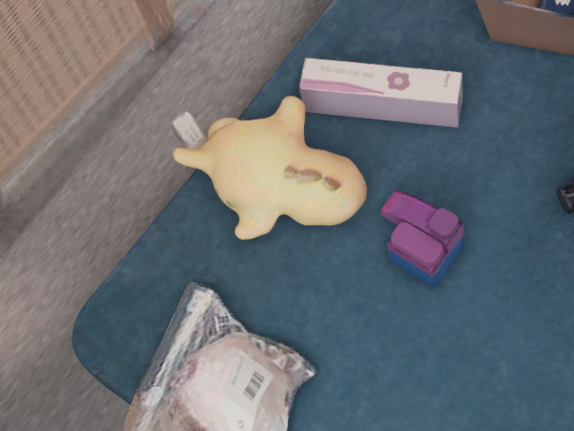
Operator: In this picture, how far from the camera is the yellow plush toy at pixel [241, 170]? Answer in meters. No need to be exact.
Robot: 1.5
Operator: Tell me by how much point [69, 94] is farther from the camera than point [213, 338]. Answer in meters. No need to be exact.
Robot: 0.9
Operator: What is the distance between the camera and the purple toy block at pixel [428, 266]? Answer in meters. No need to be exact.
Robot: 1.5
Operator: how far away is point [156, 391] from the camera in this shot
Answer in meters. No need to be exact.
Robot: 1.6
Operator: Estimate the distance between the camera and point [34, 70]. Answer in meters. No need to be exact.
Robot: 2.4
Operator: Distance from camera to point [440, 80]: does it exceed 1.2 m? (Y/N)
Robot: Y
